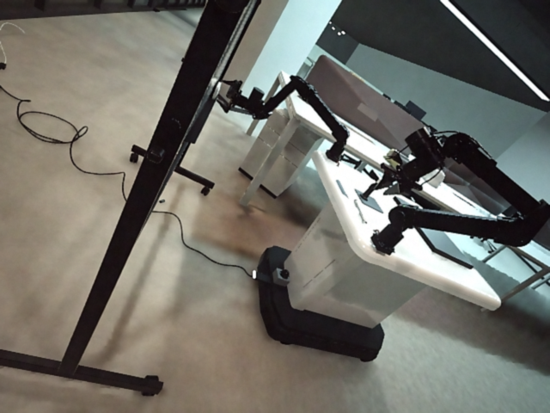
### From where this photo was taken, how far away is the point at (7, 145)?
The depth of the point at (7, 145) is 4.4 feet.

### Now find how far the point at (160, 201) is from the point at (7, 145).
The point at (7, 145) and the point at (160, 201) sit about 2.3 feet from each other.

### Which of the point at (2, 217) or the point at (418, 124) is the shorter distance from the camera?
In the comparison between the point at (2, 217) and the point at (418, 124), the closer to the camera is the point at (2, 217).

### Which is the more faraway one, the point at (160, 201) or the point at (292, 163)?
Of the point at (160, 201) and the point at (292, 163), the more remote from the camera is the point at (292, 163).

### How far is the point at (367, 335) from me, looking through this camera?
The distance from the camera to the point at (367, 335) comes out to 4.9 feet.

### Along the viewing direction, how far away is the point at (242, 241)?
From the lens, the point at (242, 241) is about 5.8 feet away.

